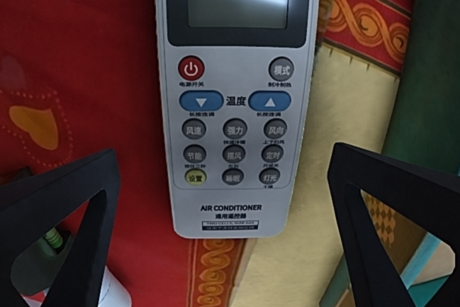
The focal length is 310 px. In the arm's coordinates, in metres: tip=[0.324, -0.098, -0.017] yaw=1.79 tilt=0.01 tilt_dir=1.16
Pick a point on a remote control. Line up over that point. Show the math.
Remote control: pixel (232, 85)
Going straight down, the gripper lands at: (222, 137)
Offset right in the picture ≈ 0.004 m
Offset up in the picture ≈ 0.021 m
Picture right, in the arm's axes = (cos(yaw), sin(yaw)) = (cos(1.79), sin(1.79)) = (-0.217, 0.976)
Picture up, in the arm's axes = (-sin(yaw), cos(yaw)) = (-0.976, -0.217)
Move = offset right * picture right + offset up * picture up = 0.004 * (-0.217, 0.976) + 0.021 * (-0.976, -0.217) = (-0.021, -0.001) m
Goal = tip + move = (0.324, -0.098) + (-0.021, -0.001) = (0.303, -0.099) m
Distance to move = sqrt((-0.021)^2 + (-0.001)^2) = 0.021 m
Lined up before moving (within 0.02 m)? 0.021 >= 0.02, so no
